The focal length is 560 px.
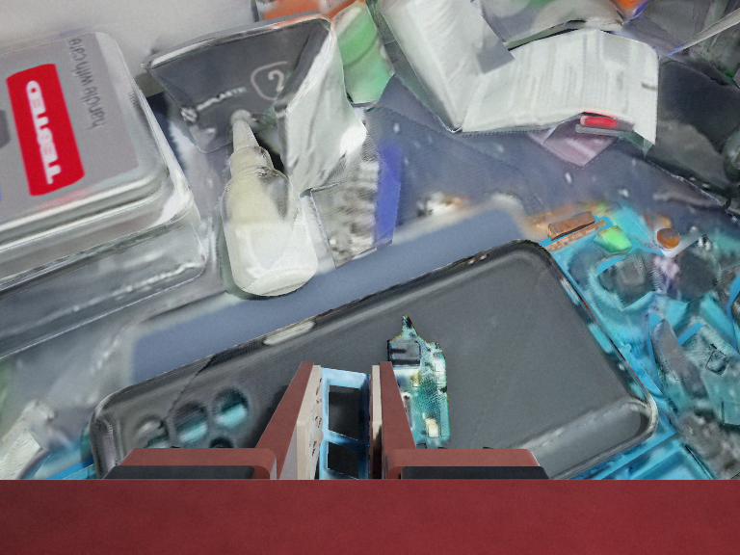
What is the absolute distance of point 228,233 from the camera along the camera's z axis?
0.690ft

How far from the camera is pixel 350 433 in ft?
0.601

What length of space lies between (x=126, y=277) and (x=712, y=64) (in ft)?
0.986

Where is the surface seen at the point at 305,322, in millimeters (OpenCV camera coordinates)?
(-22, 15, 194)

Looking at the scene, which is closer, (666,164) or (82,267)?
(82,267)

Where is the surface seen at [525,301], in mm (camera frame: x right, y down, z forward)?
(57, 9, 207)

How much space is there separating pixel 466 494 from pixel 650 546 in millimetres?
23

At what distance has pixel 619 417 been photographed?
186 millimetres

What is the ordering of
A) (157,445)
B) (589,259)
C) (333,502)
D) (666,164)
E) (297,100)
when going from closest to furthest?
(333,502)
(157,445)
(297,100)
(589,259)
(666,164)

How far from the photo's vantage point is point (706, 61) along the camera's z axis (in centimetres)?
29.2

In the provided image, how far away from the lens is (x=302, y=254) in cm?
20.4

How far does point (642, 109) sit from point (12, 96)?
259mm

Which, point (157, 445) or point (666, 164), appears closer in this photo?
point (157, 445)

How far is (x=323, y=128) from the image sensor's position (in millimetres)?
229

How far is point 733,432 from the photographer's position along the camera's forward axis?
0.190m

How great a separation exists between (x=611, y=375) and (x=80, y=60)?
0.229m

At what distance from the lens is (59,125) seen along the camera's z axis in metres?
0.198
